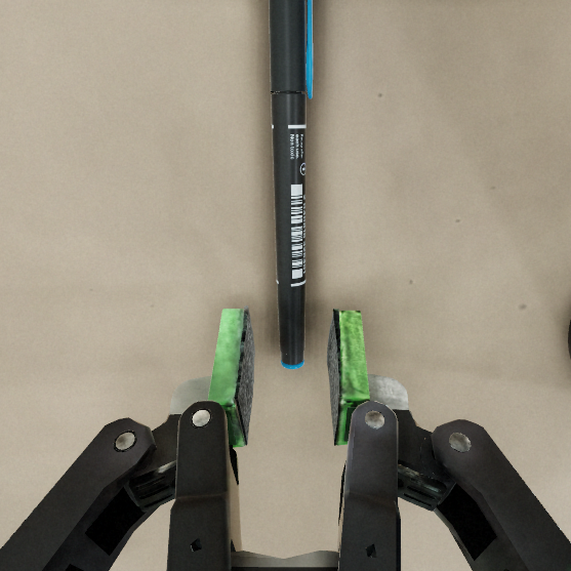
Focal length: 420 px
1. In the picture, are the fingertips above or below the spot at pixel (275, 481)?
Above.
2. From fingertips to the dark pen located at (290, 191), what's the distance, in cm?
4.8
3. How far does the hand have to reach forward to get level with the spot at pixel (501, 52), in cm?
4.4
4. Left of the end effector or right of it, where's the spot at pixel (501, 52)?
right
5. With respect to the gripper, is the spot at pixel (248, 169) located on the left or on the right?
left
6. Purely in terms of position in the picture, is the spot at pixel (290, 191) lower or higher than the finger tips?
Higher.
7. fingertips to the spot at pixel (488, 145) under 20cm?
Yes.
